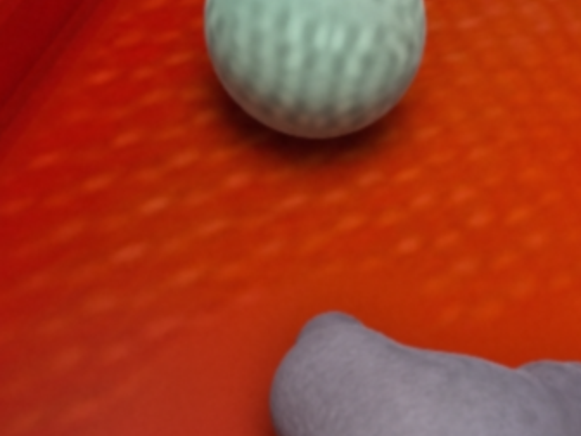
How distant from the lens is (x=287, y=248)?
18.1cm

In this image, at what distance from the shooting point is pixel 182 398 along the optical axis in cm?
16.3

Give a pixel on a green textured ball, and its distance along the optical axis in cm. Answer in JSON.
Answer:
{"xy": [286, 57], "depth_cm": 16.7}

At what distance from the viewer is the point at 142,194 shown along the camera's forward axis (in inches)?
7.35

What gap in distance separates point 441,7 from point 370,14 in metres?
0.060

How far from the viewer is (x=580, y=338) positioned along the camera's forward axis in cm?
17.3

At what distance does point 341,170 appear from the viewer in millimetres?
192

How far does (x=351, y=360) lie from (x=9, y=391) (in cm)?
6.0

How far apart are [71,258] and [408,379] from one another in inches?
2.89

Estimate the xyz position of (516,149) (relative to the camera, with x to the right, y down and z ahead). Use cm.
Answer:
(4.7, -1.4, 19.8)

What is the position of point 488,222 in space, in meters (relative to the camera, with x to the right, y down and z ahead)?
(0.039, 0.001, 0.187)

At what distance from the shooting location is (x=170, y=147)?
7.61 inches

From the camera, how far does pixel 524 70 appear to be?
21.1 centimetres

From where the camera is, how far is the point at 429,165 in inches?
7.65

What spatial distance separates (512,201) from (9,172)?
0.316 ft
